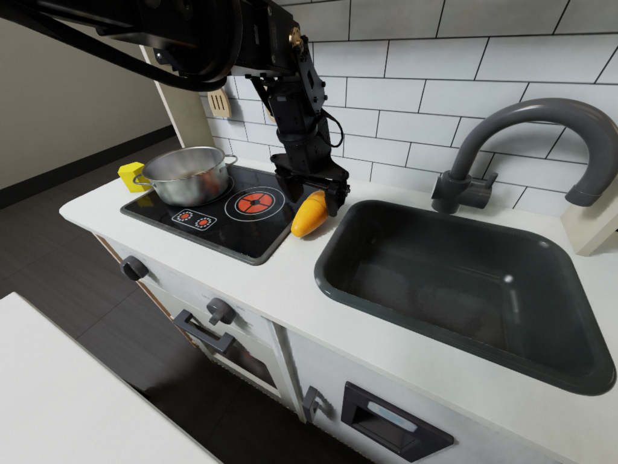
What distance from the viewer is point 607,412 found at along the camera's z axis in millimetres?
157

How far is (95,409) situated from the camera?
0.274m

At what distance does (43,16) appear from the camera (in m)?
0.067

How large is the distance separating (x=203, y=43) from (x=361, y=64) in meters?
0.260

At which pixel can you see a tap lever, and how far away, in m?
[487,186], 0.286 m

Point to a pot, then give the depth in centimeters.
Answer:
(176,188), 32.9 centimeters

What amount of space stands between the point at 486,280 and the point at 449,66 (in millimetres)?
263

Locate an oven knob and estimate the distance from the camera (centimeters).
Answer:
(214,308), 28.4 centimeters

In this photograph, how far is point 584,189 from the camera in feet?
0.714

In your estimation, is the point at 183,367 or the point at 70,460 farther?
the point at 183,367

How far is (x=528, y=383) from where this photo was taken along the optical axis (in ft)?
0.561

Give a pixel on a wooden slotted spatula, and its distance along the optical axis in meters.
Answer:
(215, 96), 0.402 meters

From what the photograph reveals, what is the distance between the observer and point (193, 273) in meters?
0.266

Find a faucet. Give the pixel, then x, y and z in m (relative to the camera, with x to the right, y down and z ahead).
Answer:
(602, 145), at (0.245, -0.072, 0.197)

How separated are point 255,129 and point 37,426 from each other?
1.593ft

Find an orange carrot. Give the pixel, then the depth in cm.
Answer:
[304,220], 28.3 cm

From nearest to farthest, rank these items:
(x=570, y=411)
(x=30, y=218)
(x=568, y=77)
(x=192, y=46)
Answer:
(x=192, y=46), (x=570, y=411), (x=568, y=77), (x=30, y=218)

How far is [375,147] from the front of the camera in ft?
1.159

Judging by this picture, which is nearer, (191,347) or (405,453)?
(405,453)

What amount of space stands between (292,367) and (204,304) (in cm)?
15.6

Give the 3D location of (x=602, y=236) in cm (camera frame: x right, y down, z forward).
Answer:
(29.1, 0.4, 23.5)

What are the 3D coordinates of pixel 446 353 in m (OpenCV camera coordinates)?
(0.110, 0.097, 0.189)

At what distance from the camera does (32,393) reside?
290mm
